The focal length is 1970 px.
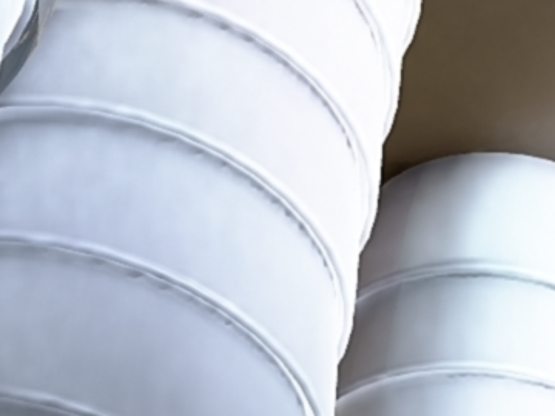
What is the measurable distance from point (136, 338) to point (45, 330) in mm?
17

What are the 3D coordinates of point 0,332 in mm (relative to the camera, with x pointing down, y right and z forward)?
(23, -51, 366)

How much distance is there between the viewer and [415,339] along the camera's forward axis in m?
0.571

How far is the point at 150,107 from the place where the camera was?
404 mm

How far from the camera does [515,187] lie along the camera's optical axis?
0.608m

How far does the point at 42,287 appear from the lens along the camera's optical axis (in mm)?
375

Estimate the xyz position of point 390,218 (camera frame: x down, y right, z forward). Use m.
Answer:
(0.003, 0.035, 0.616)

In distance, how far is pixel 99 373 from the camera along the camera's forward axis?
0.363 m

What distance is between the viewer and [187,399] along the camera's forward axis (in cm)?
37.0

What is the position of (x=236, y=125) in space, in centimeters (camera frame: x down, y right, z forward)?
(-1.7, -0.9, 41.1)

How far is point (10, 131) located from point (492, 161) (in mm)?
248

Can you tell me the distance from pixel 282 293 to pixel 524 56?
21.4 centimetres

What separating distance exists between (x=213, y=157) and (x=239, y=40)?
33mm

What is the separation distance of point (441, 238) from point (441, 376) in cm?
5.1

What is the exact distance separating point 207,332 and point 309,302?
0.111 feet

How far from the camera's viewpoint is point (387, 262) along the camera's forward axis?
1.966ft

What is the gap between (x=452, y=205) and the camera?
605 mm

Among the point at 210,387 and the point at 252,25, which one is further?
the point at 252,25

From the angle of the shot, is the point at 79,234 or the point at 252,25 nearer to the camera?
the point at 79,234

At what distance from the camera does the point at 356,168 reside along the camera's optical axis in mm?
456
